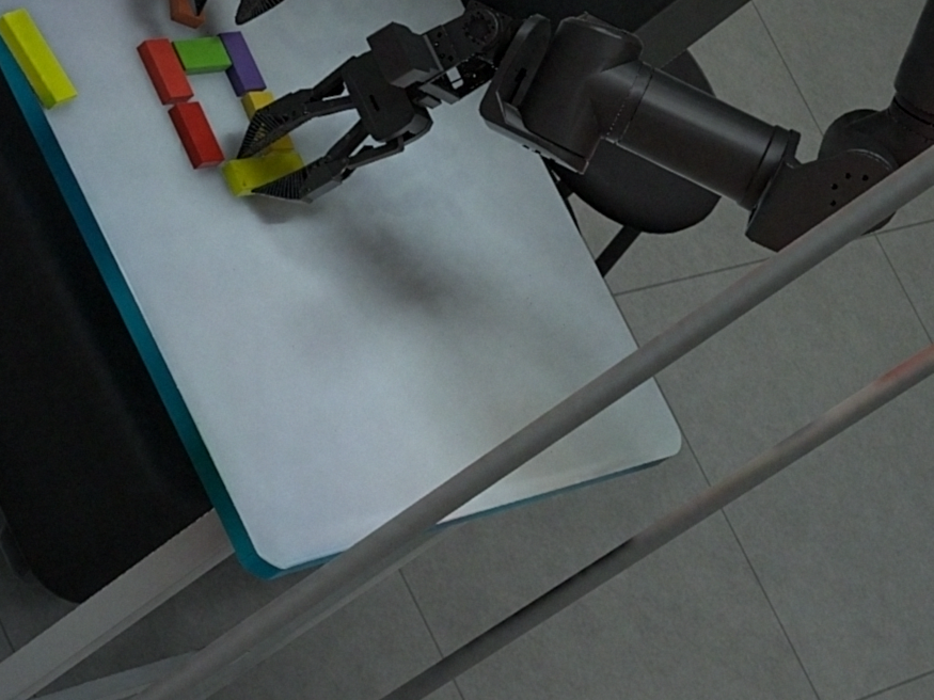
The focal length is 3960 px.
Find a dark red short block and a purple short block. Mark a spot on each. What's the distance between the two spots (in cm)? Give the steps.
Dark red short block: pixel (190, 134), depth ≈ 353.9 cm
Purple short block: pixel (239, 78), depth ≈ 361.9 cm
Gap across the image ≈ 7.1 cm
Depth gap = 361.9 - 353.9 = 8.0 cm
Distance = √(gap across the image² + depth gap²) = √(7.1² + 8.0²) = 10.7 cm
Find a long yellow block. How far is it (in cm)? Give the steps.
Pixel: (50, 92)
Edge pixels: (7, 13), (64, 104)
Size in pixels = √((64 - 7)² + (104 - 13)²) = 107 px
Actual size ≈ 9.4 cm
Depth = focal length · actual size / size in pixels = 3960 · 9.4 / 107 = 347.9 cm
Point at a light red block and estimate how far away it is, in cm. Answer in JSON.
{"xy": [170, 92], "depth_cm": 354.7}
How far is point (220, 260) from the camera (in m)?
3.511
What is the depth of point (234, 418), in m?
3.430
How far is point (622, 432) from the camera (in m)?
3.763
